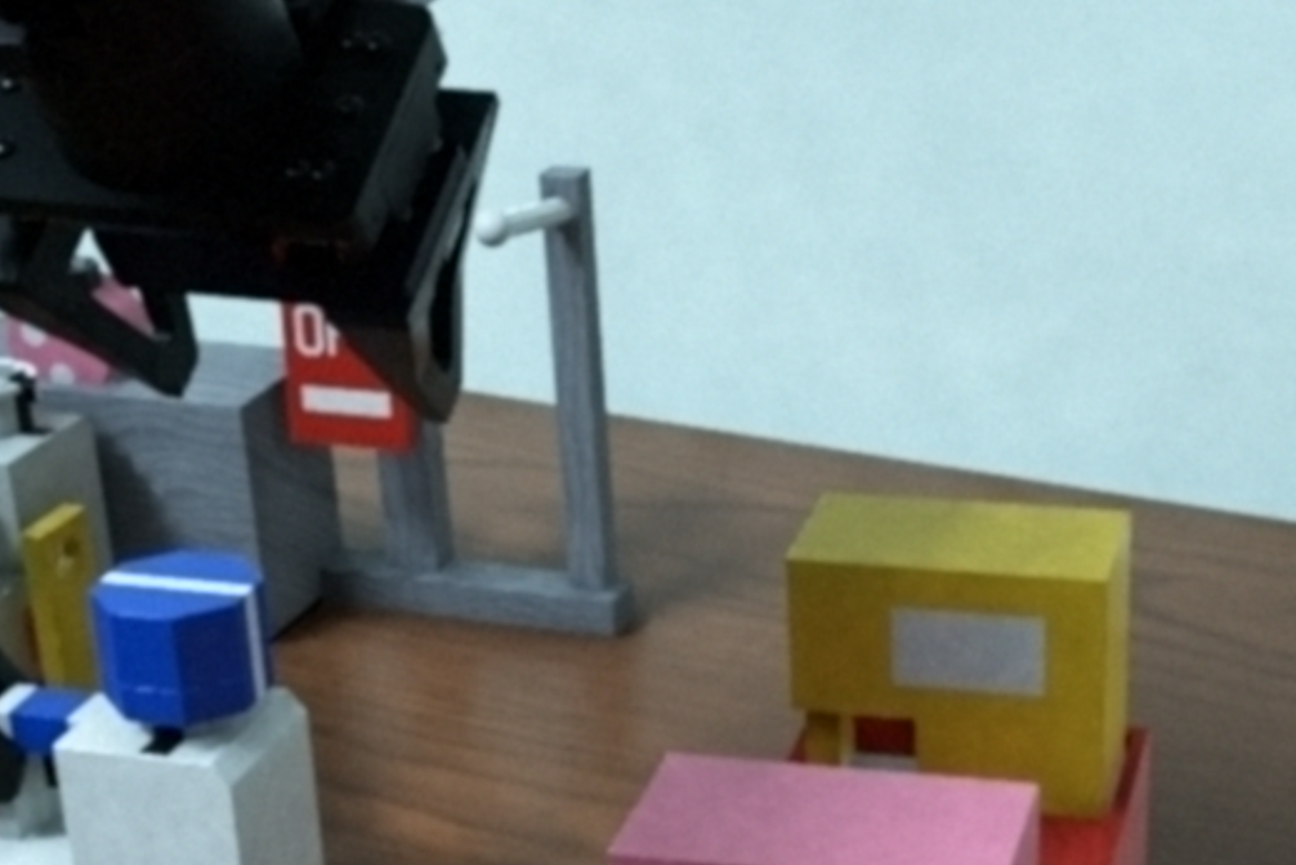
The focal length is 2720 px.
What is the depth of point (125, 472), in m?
0.948
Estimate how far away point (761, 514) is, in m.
1.063
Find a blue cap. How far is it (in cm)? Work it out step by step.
Location: (180, 631)
Edges: (97, 651), (268, 627)
Size in pixels = √((268 - 97)² + (651 - 627)²) = 173 px
True size ≈ 4.4 cm
Distance from the camera = focal length × true size / size in pixels = 2720 × 4.4 / 173 = 69.2 cm
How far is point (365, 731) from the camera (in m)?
0.903
